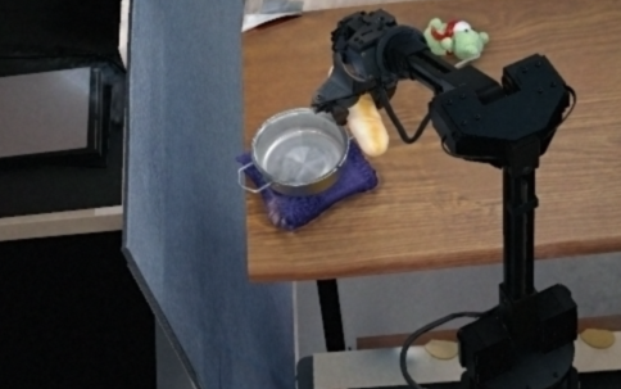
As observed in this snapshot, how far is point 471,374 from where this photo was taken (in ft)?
5.721

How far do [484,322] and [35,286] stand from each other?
29.09 inches

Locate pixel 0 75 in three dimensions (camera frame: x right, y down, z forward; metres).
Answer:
(-0.336, -0.129, 2.144)

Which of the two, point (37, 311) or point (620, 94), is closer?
point (620, 94)

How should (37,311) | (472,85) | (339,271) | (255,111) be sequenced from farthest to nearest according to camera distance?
(37,311), (255,111), (339,271), (472,85)

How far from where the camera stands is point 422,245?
1.967 m

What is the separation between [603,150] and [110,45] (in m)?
0.547

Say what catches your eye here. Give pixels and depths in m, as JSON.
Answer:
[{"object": "flat square slab", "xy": [77, 130], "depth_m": 2.064}, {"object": "baguette", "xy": [370, 135], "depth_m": 1.923}, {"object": "green plush toy", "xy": [468, 49], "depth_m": 2.083}, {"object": "purple folded towel", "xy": [288, 218], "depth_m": 1.981}, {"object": "silver metal pot", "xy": [311, 141], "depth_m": 2.031}]

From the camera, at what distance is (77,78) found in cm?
210.7

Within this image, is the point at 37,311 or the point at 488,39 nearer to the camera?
the point at 488,39

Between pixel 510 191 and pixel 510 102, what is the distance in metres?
0.088

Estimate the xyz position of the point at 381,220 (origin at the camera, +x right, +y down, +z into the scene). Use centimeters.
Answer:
(7.2, 2.6, 199.1)

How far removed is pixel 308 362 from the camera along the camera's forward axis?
6.384 feet

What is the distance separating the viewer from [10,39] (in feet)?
7.134

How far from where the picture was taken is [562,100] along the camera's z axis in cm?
154.8

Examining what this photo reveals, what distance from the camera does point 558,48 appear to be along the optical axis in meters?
2.103

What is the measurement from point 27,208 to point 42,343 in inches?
11.74

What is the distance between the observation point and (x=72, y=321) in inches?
89.05
